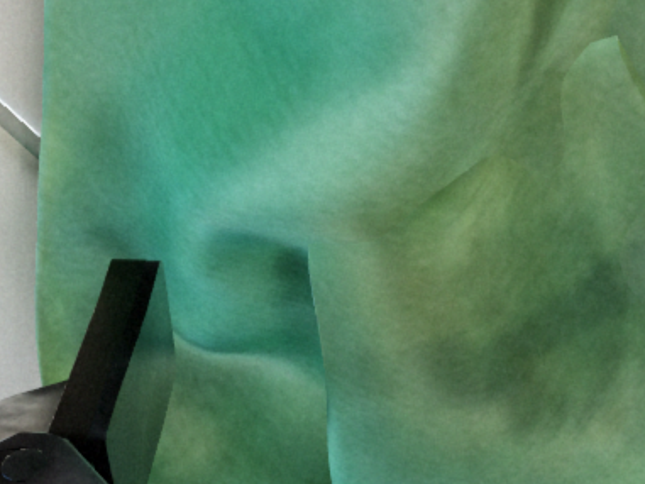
How far back from the lens is the spot at pixel [263, 457]?
8.4 in
How far back from the lens is the spot at pixel [143, 330]?
6.3 in
How far back from the lens is the spot at pixel [298, 462]?
8.5 in
How far back from the lens is the spot at pixel [525, 337]?
7.1 in
How far back from the lens is the spot at pixel [24, 312]?
8.3 in
How far back from the lens is the spot at pixel [239, 48]?
6.1 in
How far is it from the spot at pixel [525, 337] over to the spot at pixel [202, 415]?
2.5 in
